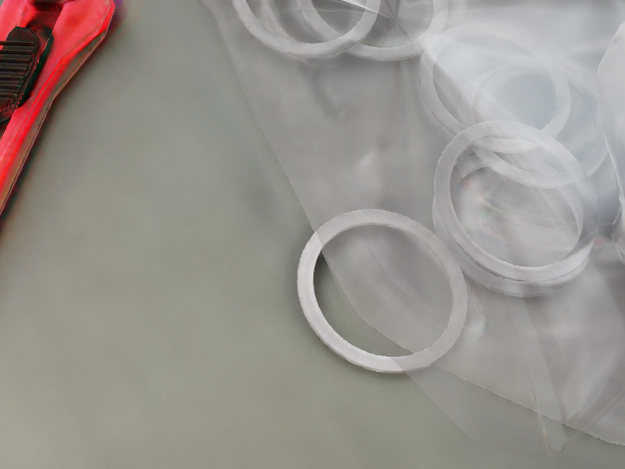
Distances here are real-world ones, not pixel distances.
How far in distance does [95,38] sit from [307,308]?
0.411ft

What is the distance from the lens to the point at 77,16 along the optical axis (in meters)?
0.532

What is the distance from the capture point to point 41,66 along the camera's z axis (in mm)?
518

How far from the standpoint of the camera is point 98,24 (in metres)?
0.533

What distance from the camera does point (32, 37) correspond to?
51.7cm

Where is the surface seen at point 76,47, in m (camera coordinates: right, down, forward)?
(-0.083, -0.066, 0.527)

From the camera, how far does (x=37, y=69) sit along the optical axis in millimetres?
518

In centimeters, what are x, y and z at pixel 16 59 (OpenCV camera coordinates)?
(-10.1, -6.0, 51.0)

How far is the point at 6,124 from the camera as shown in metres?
0.510

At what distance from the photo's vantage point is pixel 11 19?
1.722 feet

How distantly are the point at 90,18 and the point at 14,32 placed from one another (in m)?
0.030

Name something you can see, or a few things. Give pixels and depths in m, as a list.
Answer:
- red box cutter (41, 21): 0.533 m

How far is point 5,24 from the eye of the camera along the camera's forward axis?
0.524m
